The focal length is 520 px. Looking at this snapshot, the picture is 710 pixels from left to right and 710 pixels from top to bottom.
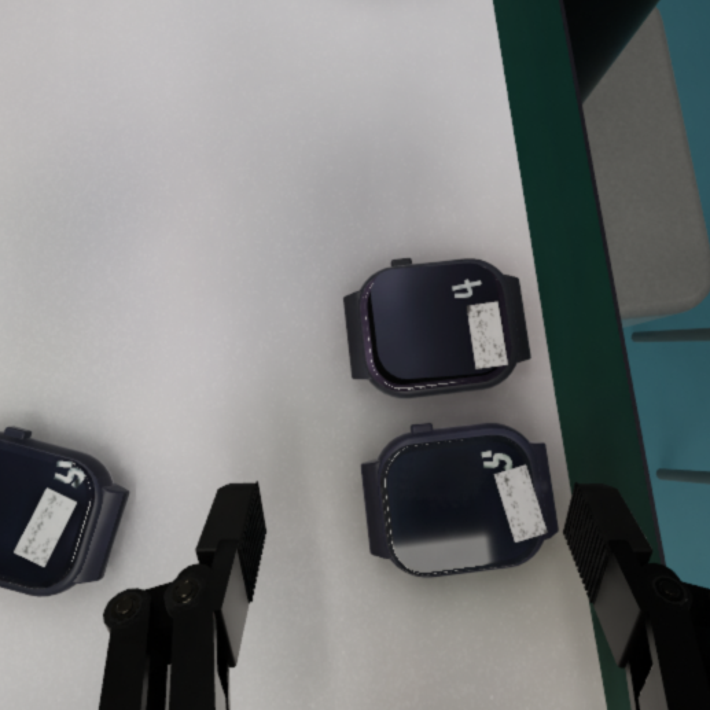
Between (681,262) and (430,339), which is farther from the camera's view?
(681,262)

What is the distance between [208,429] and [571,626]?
0.128 metres

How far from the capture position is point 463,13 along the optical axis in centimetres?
17.7

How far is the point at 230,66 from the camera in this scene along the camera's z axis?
0.177 meters

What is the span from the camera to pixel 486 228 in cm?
17.1

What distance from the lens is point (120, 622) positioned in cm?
9.1

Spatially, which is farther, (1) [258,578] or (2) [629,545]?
(1) [258,578]

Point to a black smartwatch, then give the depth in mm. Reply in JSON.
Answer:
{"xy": [28, 533], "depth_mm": 154}

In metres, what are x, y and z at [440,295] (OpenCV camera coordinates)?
(0.026, -0.018, 0.156)

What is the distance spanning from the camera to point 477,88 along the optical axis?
0.175m

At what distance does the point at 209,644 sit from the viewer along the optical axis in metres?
0.088

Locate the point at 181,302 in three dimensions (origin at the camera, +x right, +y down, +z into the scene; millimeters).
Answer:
(-57, -18, 172)

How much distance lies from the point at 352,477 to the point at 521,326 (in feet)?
0.233

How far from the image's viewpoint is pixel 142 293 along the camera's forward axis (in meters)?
0.172

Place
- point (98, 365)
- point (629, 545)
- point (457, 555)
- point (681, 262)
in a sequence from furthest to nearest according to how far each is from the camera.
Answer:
point (681, 262), point (98, 365), point (457, 555), point (629, 545)

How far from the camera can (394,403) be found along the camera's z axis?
16.8 cm

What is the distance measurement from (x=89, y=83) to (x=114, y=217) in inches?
1.99

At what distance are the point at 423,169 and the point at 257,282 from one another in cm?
6.9
